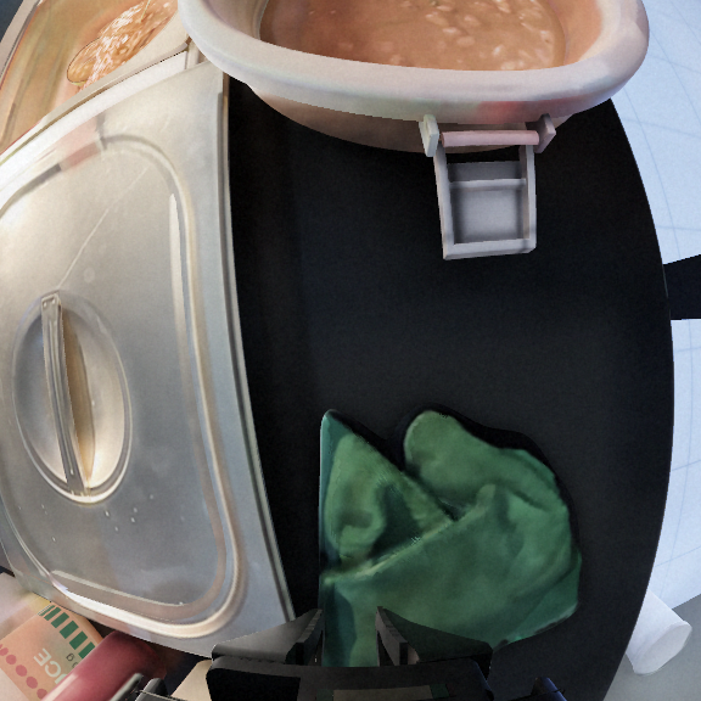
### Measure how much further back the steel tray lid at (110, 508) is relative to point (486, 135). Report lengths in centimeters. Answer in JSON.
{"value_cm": 7}

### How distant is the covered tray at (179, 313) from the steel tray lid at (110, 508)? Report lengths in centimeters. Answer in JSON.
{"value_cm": 12}

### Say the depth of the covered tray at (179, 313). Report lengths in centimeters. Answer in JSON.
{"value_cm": 15}

